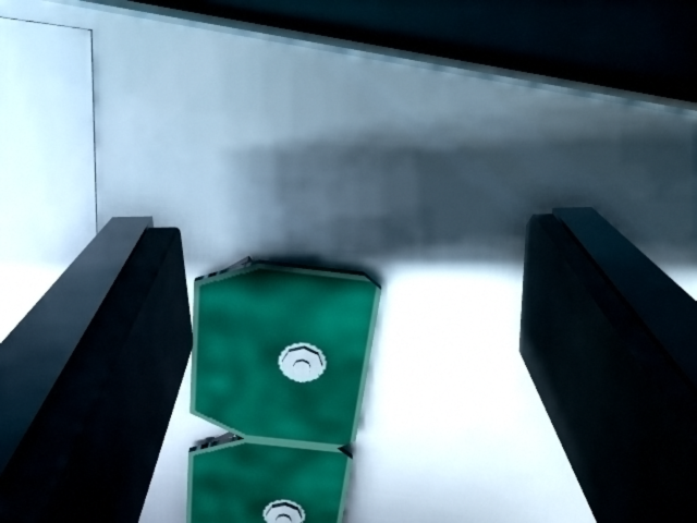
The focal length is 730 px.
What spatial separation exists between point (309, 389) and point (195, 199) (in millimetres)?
31

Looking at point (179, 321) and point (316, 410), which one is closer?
point (179, 321)

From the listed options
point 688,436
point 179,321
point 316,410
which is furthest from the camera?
point 316,410

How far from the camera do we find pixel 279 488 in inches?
4.32

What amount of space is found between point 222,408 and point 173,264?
38mm

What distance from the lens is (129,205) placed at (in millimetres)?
91

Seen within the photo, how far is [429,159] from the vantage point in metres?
0.088

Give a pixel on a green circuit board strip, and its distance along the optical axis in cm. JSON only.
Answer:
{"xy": [280, 316], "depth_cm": 9.6}

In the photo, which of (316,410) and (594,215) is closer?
(594,215)

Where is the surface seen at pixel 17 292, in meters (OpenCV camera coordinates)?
(-0.044, 0.004, 0.096)

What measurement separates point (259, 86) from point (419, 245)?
2.8 cm

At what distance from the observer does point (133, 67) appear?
83 millimetres

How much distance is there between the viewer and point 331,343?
0.320 ft

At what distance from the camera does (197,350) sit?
0.098 metres

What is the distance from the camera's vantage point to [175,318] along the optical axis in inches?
2.79

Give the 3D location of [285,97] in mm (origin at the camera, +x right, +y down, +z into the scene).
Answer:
(-7, -19, 84)

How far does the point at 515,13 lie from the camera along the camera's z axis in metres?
0.086

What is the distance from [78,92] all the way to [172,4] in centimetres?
1.5
